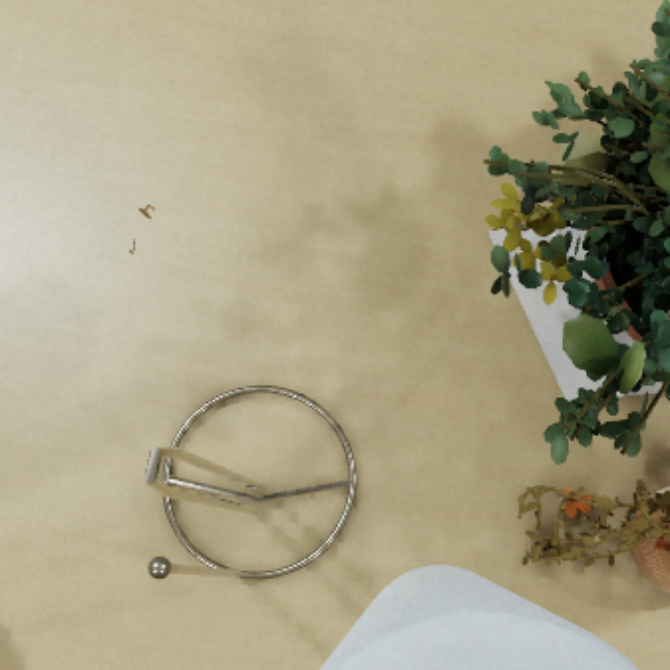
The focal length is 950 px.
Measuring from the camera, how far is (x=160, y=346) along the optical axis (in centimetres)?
69.0

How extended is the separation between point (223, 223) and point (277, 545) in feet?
0.778

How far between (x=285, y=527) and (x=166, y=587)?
0.089 metres

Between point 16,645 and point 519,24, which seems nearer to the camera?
point 16,645

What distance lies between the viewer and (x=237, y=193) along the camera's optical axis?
715mm

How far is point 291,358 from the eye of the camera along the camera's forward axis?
26.86 inches

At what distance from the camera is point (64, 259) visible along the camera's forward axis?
0.710m

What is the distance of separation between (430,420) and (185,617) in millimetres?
213

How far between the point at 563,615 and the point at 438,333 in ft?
0.705

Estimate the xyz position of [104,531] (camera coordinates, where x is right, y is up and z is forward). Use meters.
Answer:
(-0.156, -0.135, 0.660)

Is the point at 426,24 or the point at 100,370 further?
the point at 426,24

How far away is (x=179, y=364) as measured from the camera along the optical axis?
686mm

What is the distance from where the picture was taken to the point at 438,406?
66.8cm

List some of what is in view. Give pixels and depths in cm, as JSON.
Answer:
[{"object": "paper towel holder", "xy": [156, 456], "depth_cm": 39.0}]

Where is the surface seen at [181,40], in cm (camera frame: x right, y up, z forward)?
(-11.5, 22.4, 74.8)

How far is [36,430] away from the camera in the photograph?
68.0 centimetres

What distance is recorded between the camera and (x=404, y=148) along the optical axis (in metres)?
0.717

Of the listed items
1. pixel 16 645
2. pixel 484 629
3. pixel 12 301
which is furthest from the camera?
pixel 12 301
